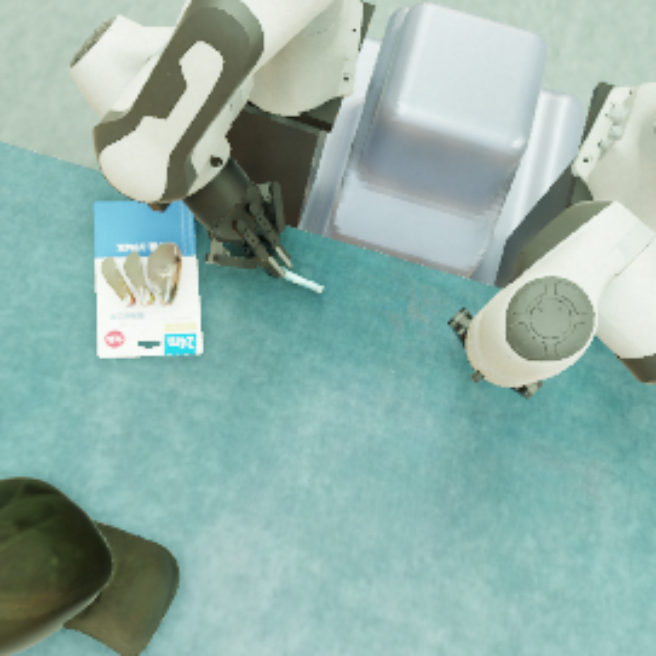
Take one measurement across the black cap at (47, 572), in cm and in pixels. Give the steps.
Physical size ≈ 15.8 cm
Opposite edges: (22, 650), (72, 501)
Size in pixels = √((72 - 22)² + (650 - 501)²) = 157 px
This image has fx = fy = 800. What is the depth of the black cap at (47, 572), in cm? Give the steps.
Distance from the camera = focal length × physical size / size in pixels = 800 × 15.8 / 157 = 80.5 cm
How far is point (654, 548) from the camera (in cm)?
96.0
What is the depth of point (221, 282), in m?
1.01
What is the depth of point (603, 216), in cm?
68.2
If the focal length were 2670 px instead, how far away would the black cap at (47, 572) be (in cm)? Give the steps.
Distance from the camera = focal length × physical size / size in pixels = 2670 × 15.8 / 157 = 268.7 cm
